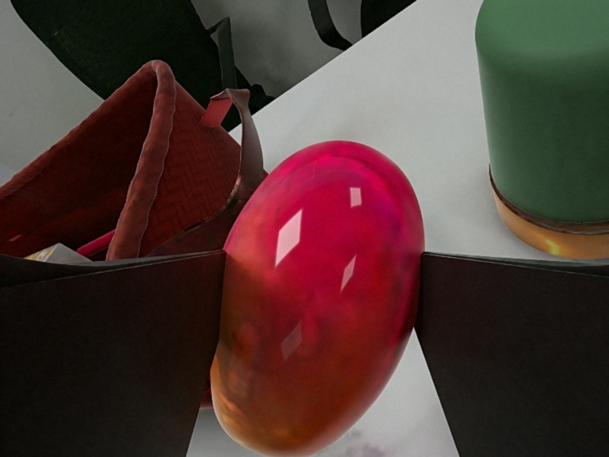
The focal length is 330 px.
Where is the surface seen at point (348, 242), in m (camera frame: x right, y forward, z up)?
(0.011, 0.082, -0.003)

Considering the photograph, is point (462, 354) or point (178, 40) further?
point (178, 40)

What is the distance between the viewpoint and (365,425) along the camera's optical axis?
0.235 m

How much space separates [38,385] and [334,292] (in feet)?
0.193

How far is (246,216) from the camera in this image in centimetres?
10.1

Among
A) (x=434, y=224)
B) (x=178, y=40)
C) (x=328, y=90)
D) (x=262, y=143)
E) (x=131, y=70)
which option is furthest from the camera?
(x=131, y=70)

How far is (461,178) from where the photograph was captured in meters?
0.269

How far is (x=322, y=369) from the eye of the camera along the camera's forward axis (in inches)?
3.28

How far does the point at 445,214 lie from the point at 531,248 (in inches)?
2.47

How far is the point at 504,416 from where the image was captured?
0.057 m

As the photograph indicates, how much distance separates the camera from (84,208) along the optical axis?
1.407ft

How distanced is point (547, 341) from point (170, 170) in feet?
0.726

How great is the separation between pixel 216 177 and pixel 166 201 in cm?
6.6

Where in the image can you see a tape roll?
[586,248]

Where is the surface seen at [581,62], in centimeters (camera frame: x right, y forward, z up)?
(8.7, 10.5, 5.2)

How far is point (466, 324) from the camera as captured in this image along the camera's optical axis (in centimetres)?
6.8

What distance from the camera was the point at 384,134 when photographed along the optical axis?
1.086 feet

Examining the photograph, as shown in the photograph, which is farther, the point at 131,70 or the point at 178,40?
the point at 131,70
